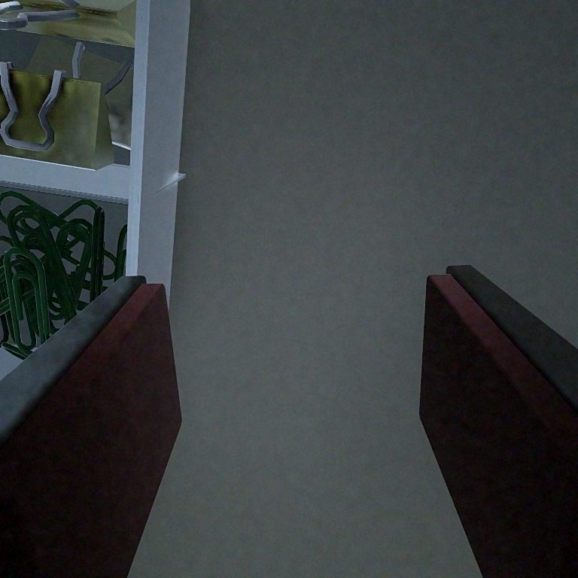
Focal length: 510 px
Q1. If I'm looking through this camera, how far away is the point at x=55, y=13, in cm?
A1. Somewhere near 8.4 centimeters.

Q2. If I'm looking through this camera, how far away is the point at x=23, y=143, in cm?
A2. Somewhere near 9.6 centimeters.

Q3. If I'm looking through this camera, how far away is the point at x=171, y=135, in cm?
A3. Somewhere near 10.0 centimeters.

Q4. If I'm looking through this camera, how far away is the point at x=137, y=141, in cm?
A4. Somewhere near 7.6 centimeters.

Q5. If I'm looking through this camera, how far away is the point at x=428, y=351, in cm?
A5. Somewhere near 7.2 centimeters.

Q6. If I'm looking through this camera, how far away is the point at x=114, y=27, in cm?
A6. Somewhere near 9.4 centimeters.

